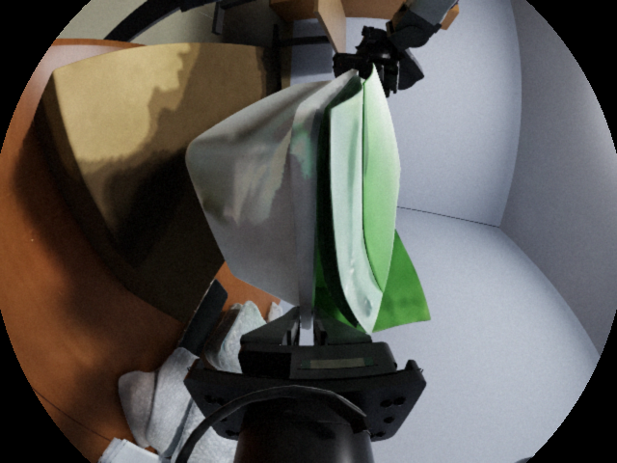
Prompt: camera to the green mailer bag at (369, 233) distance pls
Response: 0.147 m

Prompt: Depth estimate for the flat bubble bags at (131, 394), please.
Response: 0.169 m

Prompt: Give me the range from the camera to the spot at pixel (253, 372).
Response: 0.088 m

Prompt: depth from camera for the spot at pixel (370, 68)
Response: 0.238 m

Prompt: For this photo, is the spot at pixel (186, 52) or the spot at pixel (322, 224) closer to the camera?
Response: The spot at pixel (322, 224)

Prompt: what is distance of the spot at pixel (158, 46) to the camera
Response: 0.090 m

